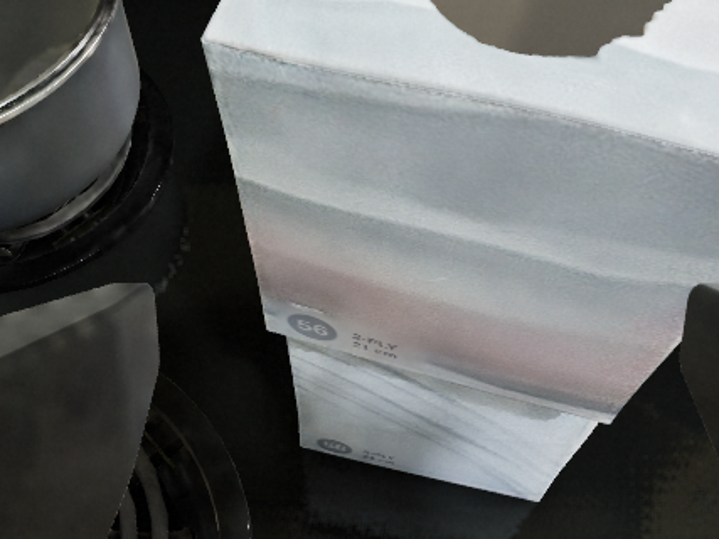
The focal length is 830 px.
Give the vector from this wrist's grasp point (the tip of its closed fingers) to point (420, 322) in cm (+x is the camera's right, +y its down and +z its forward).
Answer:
(0.9, 0.7, 13.0)

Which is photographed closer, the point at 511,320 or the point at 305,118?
the point at 305,118

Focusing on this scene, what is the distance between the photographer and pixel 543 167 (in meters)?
0.156

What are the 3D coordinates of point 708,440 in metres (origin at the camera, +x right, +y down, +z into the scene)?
(0.161, 0.079, 0.387)

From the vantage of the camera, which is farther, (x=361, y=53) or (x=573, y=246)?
(x=573, y=246)

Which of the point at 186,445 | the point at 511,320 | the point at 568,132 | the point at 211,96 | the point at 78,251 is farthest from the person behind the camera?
the point at 211,96

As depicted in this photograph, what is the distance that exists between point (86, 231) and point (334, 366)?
213 millimetres

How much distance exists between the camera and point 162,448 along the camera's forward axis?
15.16 inches

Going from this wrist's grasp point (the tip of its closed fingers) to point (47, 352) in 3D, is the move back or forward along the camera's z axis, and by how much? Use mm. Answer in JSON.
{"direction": "back", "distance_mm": 30}

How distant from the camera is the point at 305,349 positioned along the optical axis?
0.288m

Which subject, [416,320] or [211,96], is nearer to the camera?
[416,320]

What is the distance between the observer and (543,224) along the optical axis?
0.557ft

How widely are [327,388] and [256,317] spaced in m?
0.111

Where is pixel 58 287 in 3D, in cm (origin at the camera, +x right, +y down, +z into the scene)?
(-15.4, 0.9, 42.3)

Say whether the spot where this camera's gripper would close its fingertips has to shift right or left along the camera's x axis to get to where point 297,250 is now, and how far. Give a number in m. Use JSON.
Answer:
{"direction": "left", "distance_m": 0.023}

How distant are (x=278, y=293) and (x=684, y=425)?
240 millimetres

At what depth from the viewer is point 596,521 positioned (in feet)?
1.204

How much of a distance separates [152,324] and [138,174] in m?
0.392

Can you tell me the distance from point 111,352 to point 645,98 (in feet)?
0.349

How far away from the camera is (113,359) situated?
7.8 cm

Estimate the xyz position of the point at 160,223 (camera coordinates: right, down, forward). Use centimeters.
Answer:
(-10.6, -2.5, 44.4)

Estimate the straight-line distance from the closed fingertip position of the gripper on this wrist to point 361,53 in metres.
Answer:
0.071

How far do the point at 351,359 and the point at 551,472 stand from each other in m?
0.107

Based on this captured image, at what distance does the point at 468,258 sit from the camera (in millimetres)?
188

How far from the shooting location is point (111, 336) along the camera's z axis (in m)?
0.077

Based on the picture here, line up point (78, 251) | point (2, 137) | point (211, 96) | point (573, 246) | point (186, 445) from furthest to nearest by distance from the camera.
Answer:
point (211, 96) > point (78, 251) > point (186, 445) > point (2, 137) > point (573, 246)

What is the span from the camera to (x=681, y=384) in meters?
0.401
